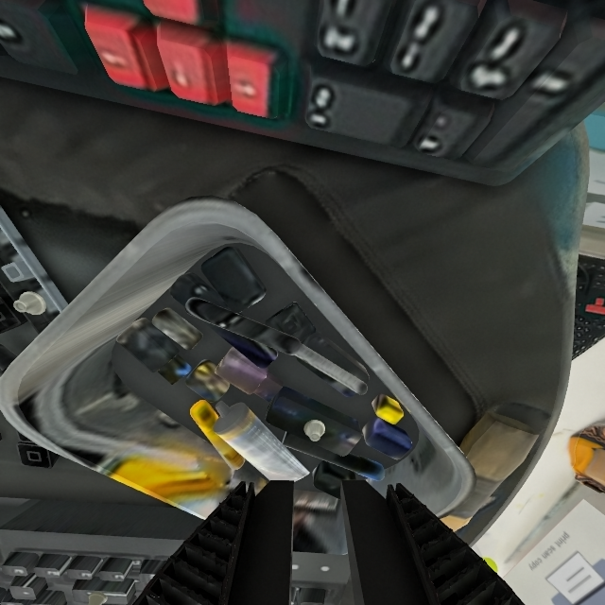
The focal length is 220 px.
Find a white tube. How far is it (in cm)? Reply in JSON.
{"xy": [273, 457], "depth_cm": 12.1}
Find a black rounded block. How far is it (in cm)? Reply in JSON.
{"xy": [229, 264], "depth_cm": 9.2}
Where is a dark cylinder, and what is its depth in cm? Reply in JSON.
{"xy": [340, 432], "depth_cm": 11.7}
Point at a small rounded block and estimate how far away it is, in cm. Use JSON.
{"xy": [186, 337], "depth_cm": 10.3}
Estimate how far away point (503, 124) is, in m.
0.066
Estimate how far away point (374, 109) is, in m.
0.067
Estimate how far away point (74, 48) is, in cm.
6.6
